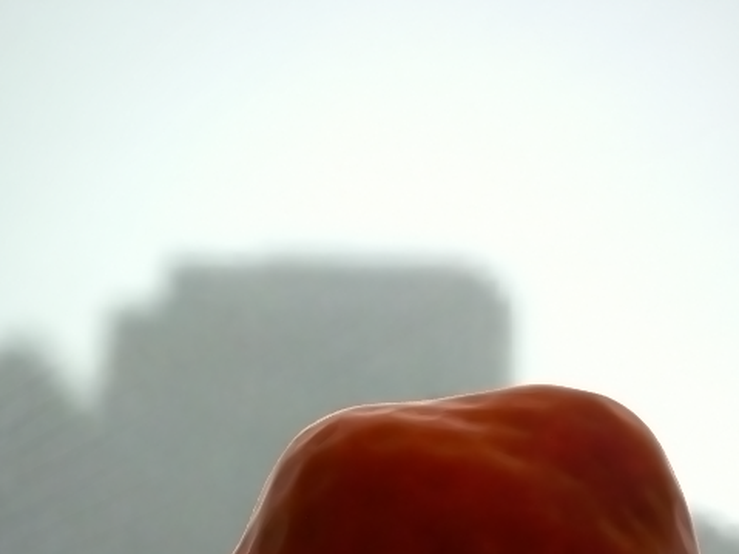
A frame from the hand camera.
(1) Give me the range from the camera to the point at (131, 338).
Solution: About 0.251 meters from the camera.
(2) Determine the distance from the point at (215, 102) to the point at (496, 415).
Solution: Best guess: 0.174 meters.
(3) Is it the point at (539, 519) or the point at (215, 102) that's farther from the camera?
Solution: Looks like the point at (215, 102).
(4) How far away from the viewer does the point at (496, 415) sit?
Solution: 0.097 meters from the camera.
(5) What distance separates the point at (529, 485) from the camera?
Solution: Depth: 0.088 meters.
